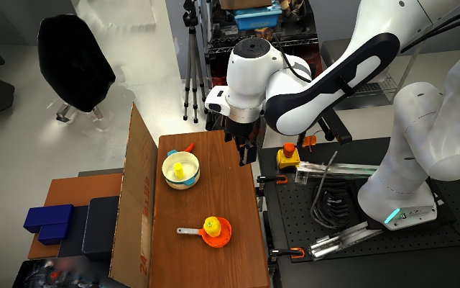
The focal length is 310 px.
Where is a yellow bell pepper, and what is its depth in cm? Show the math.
Location: (213, 226)
Edges: (205, 219), (219, 233)
Size in the image = √((219 - 205)² + (233 - 219)²) = 20 px
Real size ≈ 5.7 cm
Depth = focal length · real size / size in the image = 310 · 5.7 / 20 = 88.3 cm
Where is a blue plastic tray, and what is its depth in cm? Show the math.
Location: (260, 19)
Edges: (235, 22), (281, 11)
Size in the image = √((281 - 235)² + (22 - 11)²) = 47 px
Real size ≈ 21.2 cm
Depth = focal length · real size / size in the image = 310 · 21.2 / 47 = 139.8 cm
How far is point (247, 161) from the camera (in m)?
0.774
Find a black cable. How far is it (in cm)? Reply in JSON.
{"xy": [338, 222], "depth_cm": 92.2}
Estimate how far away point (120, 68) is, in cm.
245.6
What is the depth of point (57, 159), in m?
1.908
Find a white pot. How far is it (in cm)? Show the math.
Location: (188, 158)
Edges: (161, 167), (199, 173)
Size in the image = √((199 - 161)² + (173 - 167)²) = 38 px
Real size ≈ 12.9 cm
Depth = focal length · real size / size in the image = 310 · 12.9 / 38 = 105.2 cm
